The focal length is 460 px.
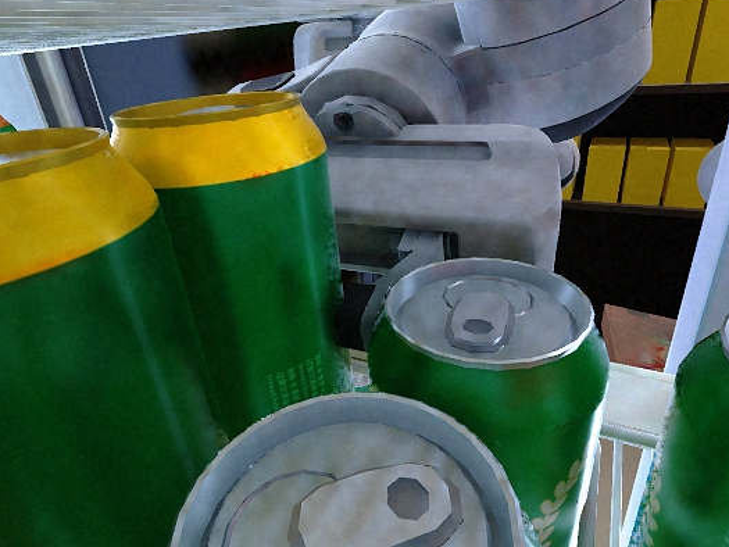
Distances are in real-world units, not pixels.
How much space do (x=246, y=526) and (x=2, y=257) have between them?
0.187ft

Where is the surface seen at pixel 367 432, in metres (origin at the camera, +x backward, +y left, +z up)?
(-0.092, -0.001, -0.031)

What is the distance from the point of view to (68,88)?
17.57 inches

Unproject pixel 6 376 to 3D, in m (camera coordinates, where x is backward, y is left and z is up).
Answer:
(-0.075, 0.058, -0.017)

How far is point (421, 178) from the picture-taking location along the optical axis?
185 millimetres

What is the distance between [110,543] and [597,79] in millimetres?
270

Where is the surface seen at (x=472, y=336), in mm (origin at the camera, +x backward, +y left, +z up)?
(-113, -27, -15)

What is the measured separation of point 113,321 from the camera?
0.279ft

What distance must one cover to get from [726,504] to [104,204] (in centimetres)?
13.6

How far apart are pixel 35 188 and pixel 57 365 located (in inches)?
1.18

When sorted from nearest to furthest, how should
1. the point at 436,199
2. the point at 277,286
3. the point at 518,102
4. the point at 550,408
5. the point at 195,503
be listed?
the point at 195,503 < the point at 550,408 < the point at 277,286 < the point at 436,199 < the point at 518,102

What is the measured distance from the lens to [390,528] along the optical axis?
0.071 metres

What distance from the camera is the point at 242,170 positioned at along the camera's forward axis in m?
0.115

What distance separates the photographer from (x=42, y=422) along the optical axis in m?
0.081

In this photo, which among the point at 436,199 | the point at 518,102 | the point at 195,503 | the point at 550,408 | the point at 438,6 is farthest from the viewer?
the point at 438,6

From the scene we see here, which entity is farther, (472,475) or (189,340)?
(189,340)

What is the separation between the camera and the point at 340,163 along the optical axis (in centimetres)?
20.6

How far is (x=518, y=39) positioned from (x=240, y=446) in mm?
230

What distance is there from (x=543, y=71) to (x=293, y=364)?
0.197m

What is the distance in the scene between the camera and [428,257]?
16.2cm

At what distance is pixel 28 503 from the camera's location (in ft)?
0.278

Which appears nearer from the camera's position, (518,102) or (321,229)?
(321,229)
